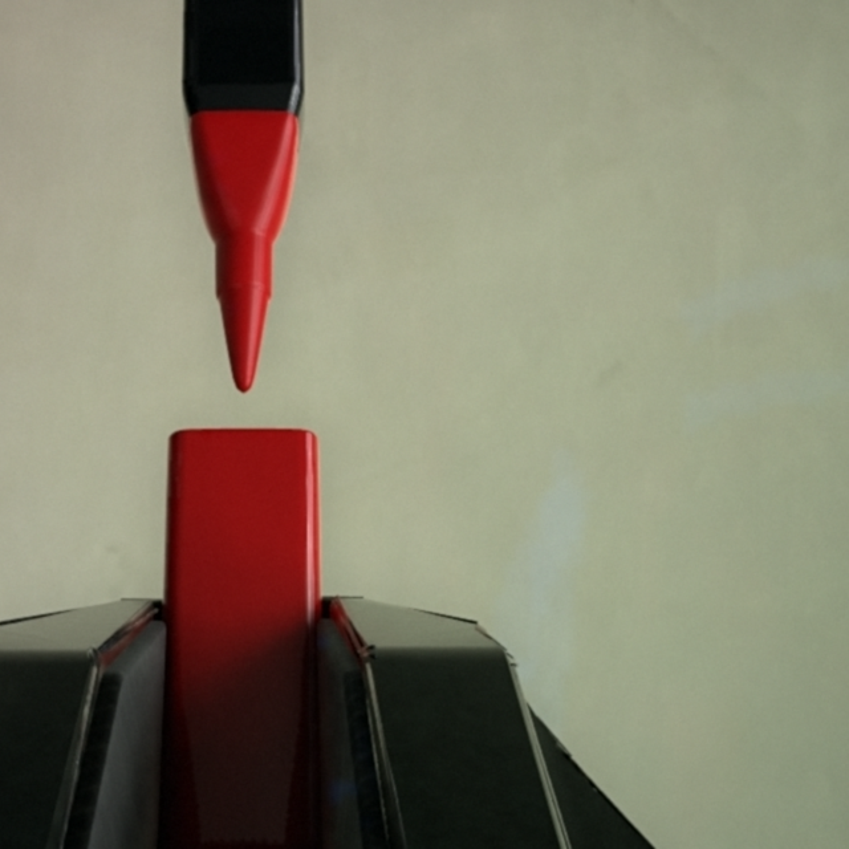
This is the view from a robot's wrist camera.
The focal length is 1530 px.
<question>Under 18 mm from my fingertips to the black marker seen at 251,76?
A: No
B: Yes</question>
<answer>A: No</answer>
